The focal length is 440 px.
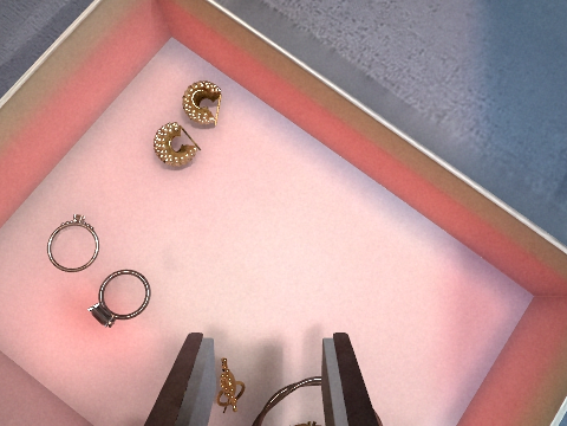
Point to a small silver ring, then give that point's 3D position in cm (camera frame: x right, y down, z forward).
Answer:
[79, 221], at (-8.3, 0.4, 18.1)

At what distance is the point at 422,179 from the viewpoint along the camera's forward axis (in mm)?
164

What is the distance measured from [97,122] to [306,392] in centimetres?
14.4

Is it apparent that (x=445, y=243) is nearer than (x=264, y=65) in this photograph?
No

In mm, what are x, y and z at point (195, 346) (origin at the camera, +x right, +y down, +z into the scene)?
(-24, 36, 122)

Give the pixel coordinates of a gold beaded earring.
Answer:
(161,141)

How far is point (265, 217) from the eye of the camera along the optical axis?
189 millimetres

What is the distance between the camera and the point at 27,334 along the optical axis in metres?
0.176

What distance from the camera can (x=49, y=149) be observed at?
0.178m

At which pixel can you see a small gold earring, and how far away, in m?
(204, 115), 0.185 m

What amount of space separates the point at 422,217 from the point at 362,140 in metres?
0.049

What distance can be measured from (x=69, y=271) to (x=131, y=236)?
2.8 cm

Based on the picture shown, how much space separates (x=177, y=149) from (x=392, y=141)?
0.304ft

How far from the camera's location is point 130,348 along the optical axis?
17.7 centimetres

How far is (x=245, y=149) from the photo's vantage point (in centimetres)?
19.4

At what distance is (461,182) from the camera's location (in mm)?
148

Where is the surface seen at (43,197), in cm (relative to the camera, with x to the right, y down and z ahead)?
(-10.1, -0.7, 18.7)

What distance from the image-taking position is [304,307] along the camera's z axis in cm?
18.3

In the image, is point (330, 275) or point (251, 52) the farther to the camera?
point (330, 275)

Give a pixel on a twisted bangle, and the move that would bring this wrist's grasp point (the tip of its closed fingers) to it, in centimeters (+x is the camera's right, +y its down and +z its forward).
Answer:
[266,410], offset (-0.2, 3.3, 4.2)
